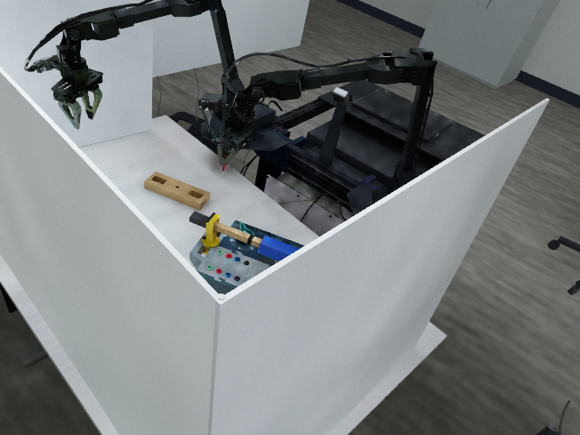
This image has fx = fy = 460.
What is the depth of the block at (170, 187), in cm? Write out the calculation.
True size ≈ 19.5 cm
Edges: (147, 178), (207, 202)
Size in the image = √((207 − 147)² + (202 − 178)²) = 65 px
Depth = focal length × true size / size in the image = 460 × 19.5 / 65 = 138.0 cm
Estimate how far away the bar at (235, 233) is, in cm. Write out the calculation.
True size ≈ 11.8 cm
Edges: (213, 224), (259, 243)
Size in the image = √((259 − 213)² + (243 − 224)²) = 50 px
Depth = focal length × true size / size in the image = 460 × 11.8 / 50 = 108.6 cm
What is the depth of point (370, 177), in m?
1.40
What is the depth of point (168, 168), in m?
1.46
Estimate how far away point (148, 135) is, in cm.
158.1
